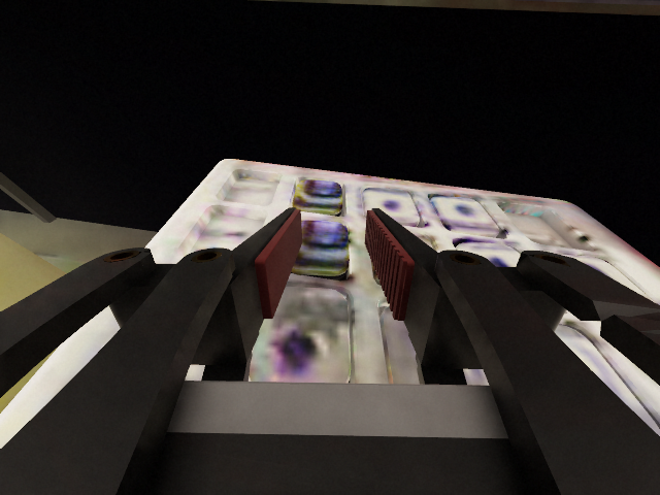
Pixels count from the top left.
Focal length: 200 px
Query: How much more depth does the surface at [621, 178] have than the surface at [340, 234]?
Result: 14.4 inches.
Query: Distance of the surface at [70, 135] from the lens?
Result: 26.3 inches.
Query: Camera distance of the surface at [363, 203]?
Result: 6.9 inches.
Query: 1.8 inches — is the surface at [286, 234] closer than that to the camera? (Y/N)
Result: N.
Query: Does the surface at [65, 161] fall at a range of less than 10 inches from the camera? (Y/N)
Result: N.
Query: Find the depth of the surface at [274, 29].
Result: 16.3 inches.
